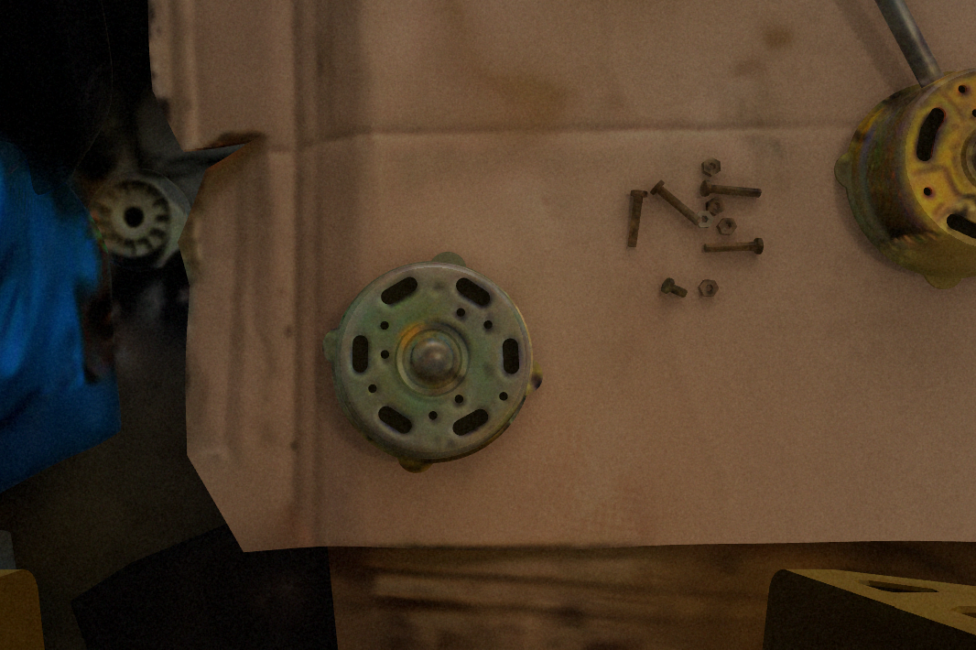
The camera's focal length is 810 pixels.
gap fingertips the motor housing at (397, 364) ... 0.218 m
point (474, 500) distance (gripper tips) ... 0.250 m
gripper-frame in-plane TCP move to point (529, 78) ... Right by 0.054 m, up by 0.071 m
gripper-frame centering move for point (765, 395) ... Right by 0.150 m, down by 0.057 m
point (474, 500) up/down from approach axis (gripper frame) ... Down by 0.099 m
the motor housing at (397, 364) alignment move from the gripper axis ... Left by 0.002 m, down by 0.036 m
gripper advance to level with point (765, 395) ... 0.239 m
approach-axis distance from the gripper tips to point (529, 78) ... 0.283 m
